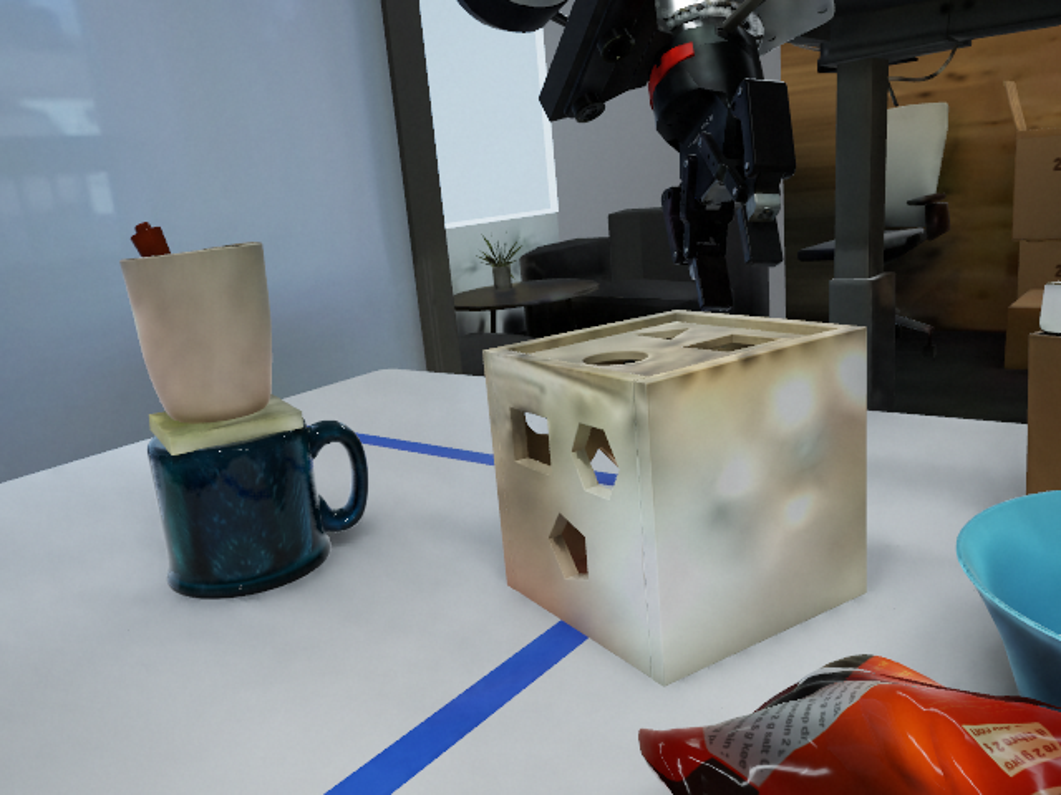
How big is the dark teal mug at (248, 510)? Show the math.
True size ≈ 12.8 cm
Endpoints: (161, 521), (367, 496)
Size in pixels = √((367 − 161)² + (521 − 496)²) = 208 px
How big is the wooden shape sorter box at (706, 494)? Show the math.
True size ≈ 19.7 cm
Endpoints: (499, 516), (866, 478)
Size in pixels = √((866 − 499)² + (516 − 478)²) = 369 px
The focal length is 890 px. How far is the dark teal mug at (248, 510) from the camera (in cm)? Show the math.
Depth = focal length × true size / size in pixels = 890 × 12.8 / 208 = 54.8 cm
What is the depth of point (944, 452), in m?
0.68
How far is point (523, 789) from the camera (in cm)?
34.7
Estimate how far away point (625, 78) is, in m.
0.61
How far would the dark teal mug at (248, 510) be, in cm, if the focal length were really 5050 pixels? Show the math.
Depth = focal length × true size / size in pixels = 5050 × 12.8 / 208 = 310.8 cm
